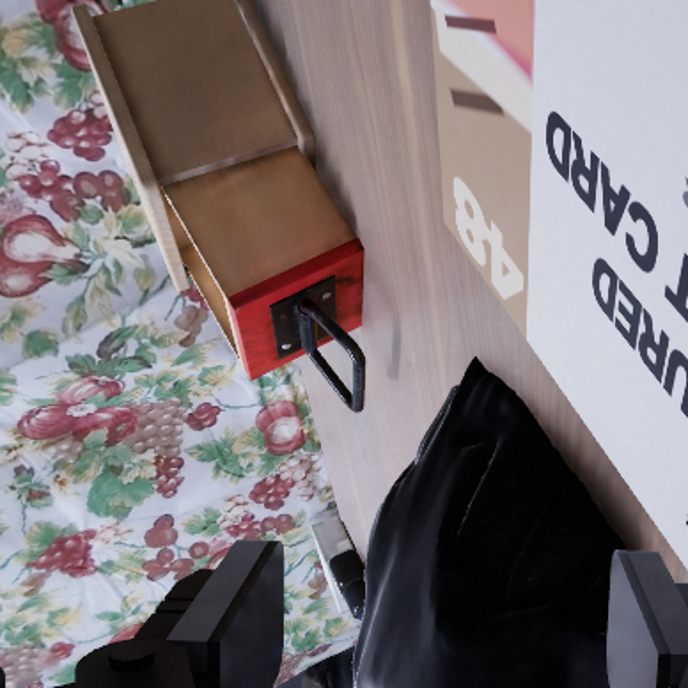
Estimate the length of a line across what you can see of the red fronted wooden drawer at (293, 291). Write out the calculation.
Real size ~ 18.0 cm
Endpoints: (223, 167), (361, 409)
Apparent size = sqrt((361 - 223)**2 + (409 - 167)**2) = 279 px
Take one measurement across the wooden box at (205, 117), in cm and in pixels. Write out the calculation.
Real size ~ 11.3 cm
Endpoints: (122, 150), (290, 84)
Apparent size = sqrt((290 - 122)**2 + (150 - 84)**2) = 180 px
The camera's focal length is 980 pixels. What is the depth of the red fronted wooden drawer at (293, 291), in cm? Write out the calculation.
Distance from the camera = focal length * real size / apparent size = 980 * 18.0 / 279 = 63.2 cm
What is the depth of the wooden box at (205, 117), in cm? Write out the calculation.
Distance from the camera = focal length * real size / apparent size = 980 * 11.3 / 180 = 61.5 cm
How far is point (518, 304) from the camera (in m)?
0.342
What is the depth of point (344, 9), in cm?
46.3
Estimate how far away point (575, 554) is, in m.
0.366
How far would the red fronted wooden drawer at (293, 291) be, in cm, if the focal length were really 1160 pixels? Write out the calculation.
Distance from the camera = focal length * real size / apparent size = 1160 * 18.0 / 279 = 74.8 cm
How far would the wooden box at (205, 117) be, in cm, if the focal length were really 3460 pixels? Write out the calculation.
Distance from the camera = focal length * real size / apparent size = 3460 * 11.3 / 180 = 217.2 cm
